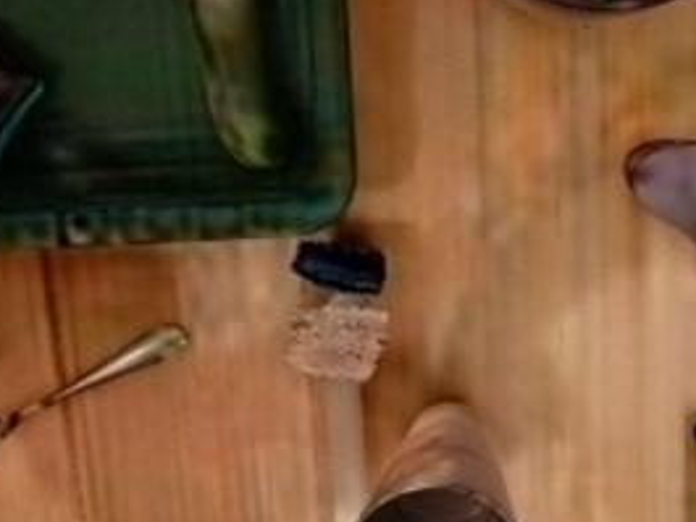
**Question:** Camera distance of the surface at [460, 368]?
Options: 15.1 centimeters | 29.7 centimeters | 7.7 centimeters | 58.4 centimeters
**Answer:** 29.7 centimeters

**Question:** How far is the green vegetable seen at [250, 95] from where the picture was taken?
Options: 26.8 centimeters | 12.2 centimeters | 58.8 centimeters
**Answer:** 26.8 centimeters

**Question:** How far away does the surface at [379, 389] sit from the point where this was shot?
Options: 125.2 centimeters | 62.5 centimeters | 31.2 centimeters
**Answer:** 31.2 centimeters

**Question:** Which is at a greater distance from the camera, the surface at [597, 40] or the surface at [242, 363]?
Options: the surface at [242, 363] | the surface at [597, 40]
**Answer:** the surface at [242, 363]

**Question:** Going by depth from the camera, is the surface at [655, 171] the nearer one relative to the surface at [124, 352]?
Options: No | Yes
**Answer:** Yes

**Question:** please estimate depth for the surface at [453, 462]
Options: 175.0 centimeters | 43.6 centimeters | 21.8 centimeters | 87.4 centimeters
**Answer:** 21.8 centimeters

